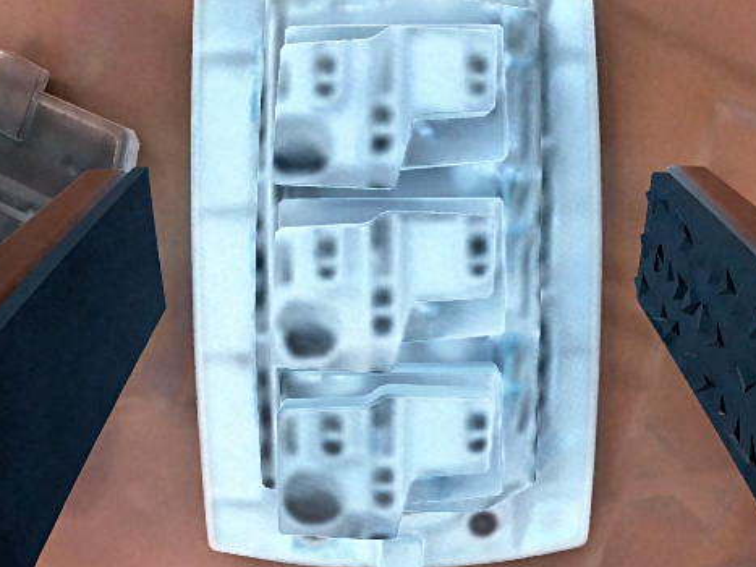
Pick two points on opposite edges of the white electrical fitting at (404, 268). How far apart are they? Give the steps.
Physical size ~ 7.3 cm
Opposite edges: (193, 268), (601, 268)
Size in the image = 601 - 193 = 408 px
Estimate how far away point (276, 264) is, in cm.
10.8
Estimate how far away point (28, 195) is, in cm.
12.9
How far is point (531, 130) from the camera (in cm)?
12.2
